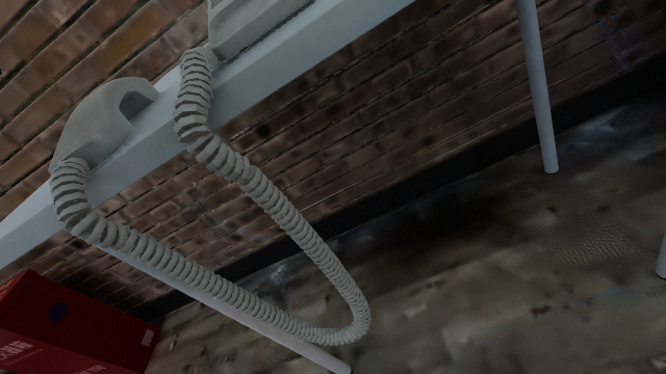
<question>depth of the white coiled phone cord seen at x=72, y=188
Report lengths in inches.</question>
<answer>6.9</answer>
<question>depth of the spot at x=25, y=316
Report lengths in inches.</question>
<answer>37.9</answer>
<question>depth of the white telephone handset seen at x=102, y=107
Report lengths in inches.</question>
<answer>9.2</answer>
<question>depth of the spot at x=566, y=42
Report lengths in inches.</question>
<answer>30.3</answer>
<question>depth of the spot at x=462, y=189
Report lengths in inches.</question>
<answer>38.6</answer>
